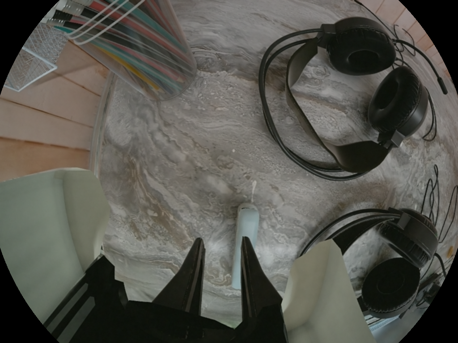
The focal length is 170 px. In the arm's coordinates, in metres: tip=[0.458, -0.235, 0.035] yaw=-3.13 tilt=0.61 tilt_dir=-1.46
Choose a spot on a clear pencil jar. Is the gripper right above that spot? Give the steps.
Clear pencil jar: at (143, 49)
Going straight down, the gripper lands at: (229, 214)
Error right in the image ≈ -0.062 m
Error up in the image ≈ 0.147 m
Image right, in the arm's axes = (cos(yaw), sin(yaw)) = (cos(-3.13), sin(-3.13)) = (-1.000, -0.012)
Image up, in the arm's axes = (-sin(yaw), cos(yaw)) = (0.012, -1.000)
Move = error right * image right + error up * image up = -0.062 * (-1.000, -0.012) + 0.147 * (0.012, -1.000) = (0.064, -0.146) m
New position = tip + move = (0.458, -0.235) + (0.064, -0.146) = (0.522, -0.381) m
Distance to move = sqrt(0.064^2 + (-0.146)^2) = 0.159 m
Lined up (within 0.02 m)? 0.159 >= 0.02, so no
